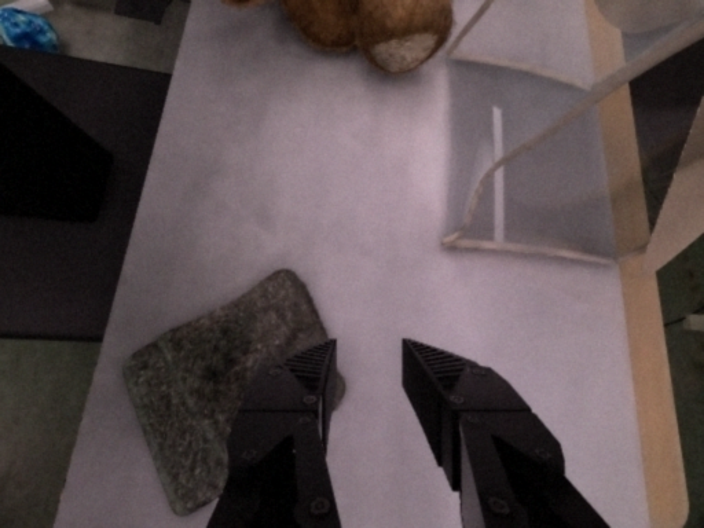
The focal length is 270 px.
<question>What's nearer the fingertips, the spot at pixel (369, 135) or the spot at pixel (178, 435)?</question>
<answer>the spot at pixel (178, 435)</answer>
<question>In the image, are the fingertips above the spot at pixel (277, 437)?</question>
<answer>yes</answer>
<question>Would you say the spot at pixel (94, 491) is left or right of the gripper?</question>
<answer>left</answer>
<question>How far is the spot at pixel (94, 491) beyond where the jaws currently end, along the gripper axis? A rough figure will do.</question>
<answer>roughly 4 cm</answer>
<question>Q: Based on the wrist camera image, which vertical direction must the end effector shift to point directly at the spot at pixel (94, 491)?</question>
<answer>down</answer>
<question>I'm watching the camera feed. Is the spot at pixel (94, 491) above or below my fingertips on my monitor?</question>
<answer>below</answer>
